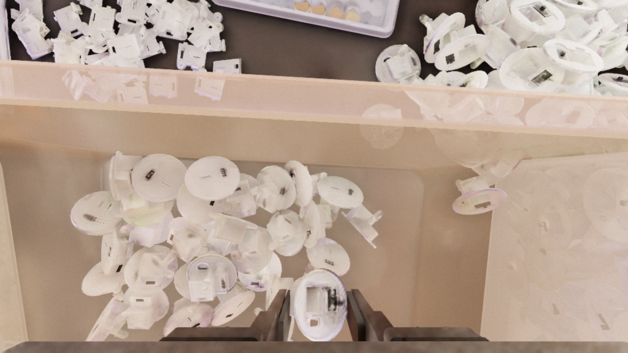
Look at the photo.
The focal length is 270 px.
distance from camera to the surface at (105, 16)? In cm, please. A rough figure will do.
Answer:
19 cm
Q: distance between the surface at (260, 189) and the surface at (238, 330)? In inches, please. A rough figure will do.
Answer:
4 in
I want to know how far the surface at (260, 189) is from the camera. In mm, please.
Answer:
184 mm
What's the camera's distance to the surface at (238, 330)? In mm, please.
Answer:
78 mm
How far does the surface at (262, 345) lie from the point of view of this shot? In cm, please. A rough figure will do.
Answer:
6 cm
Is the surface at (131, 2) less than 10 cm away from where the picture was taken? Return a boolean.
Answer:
false
